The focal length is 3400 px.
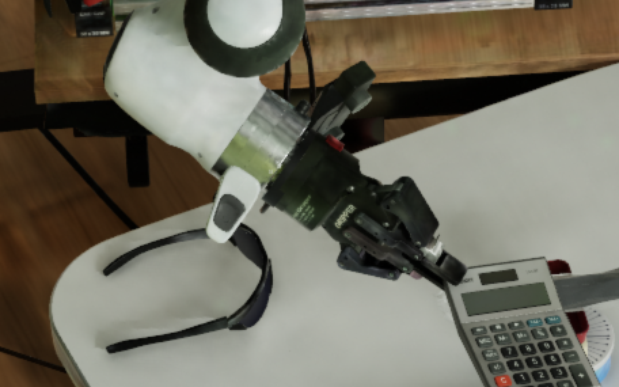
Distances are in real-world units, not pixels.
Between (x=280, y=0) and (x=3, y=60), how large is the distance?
185.7 centimetres

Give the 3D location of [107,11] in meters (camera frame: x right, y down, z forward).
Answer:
(-0.205, -0.185, 3.456)

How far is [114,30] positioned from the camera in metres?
3.496

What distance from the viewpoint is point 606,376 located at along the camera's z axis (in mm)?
3117

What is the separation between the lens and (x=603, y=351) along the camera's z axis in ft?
10.154

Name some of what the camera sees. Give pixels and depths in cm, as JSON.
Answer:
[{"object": "calculator", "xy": [516, 307], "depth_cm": 292.5}]

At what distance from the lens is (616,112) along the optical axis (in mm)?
3384

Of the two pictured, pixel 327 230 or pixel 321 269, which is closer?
pixel 327 230

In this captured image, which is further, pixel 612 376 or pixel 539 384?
pixel 612 376

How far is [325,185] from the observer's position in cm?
288.2

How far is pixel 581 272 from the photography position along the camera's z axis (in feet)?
10.562

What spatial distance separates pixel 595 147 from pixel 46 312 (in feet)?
3.592

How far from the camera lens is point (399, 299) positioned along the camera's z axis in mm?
3206

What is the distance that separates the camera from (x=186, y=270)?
3250mm

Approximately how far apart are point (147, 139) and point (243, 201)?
1.522 meters

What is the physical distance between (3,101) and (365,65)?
4.864 feet

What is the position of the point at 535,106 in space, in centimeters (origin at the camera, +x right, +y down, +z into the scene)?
(22.5, -8.7, 339.7)

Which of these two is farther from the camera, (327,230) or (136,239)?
(136,239)
